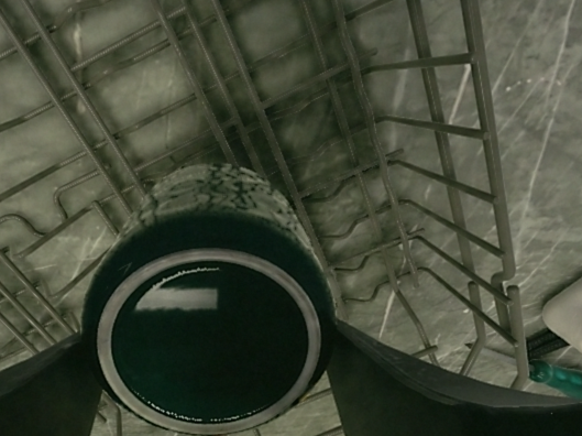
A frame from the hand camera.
Say the depth of the dark green mug at pixel (208, 298). Use centimetres. A rough figure will do. 11 centimetres
To pick up the dark green mug at pixel (208, 298), how wide is it across in centimetres? A rough figure will do. 8 centimetres
